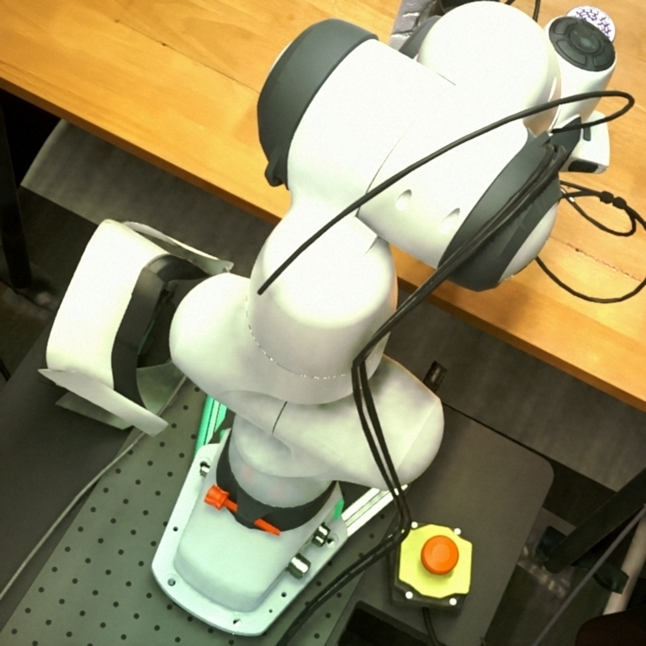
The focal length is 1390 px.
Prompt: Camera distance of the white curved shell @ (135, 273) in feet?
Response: 4.7

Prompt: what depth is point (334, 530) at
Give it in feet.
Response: 4.9

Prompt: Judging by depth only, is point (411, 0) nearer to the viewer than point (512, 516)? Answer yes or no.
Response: no

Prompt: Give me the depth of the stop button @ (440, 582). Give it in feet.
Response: 4.9

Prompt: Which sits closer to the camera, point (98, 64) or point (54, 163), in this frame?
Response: point (98, 64)

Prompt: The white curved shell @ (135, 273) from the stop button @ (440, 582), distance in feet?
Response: 1.5

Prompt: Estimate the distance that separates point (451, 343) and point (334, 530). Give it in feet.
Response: 3.7

